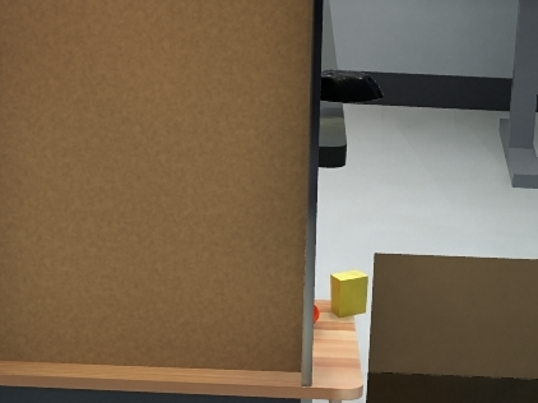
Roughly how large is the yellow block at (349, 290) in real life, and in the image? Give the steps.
Real span ≈ 4.6 cm
Endpoints: (349, 271), (349, 315)
Span in the image = 315 - 271 = 44 px
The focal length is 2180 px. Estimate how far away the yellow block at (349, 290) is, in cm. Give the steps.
Distance = focal length · real span / span in the image = 2180 · 4.6 / 44 = 227.9 cm
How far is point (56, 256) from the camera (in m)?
2.079
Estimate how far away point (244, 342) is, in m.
2.096
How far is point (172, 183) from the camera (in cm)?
204.8
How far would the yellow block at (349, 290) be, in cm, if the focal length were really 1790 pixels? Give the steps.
Distance = focal length · real span / span in the image = 1790 · 4.6 / 44 = 187.1 cm
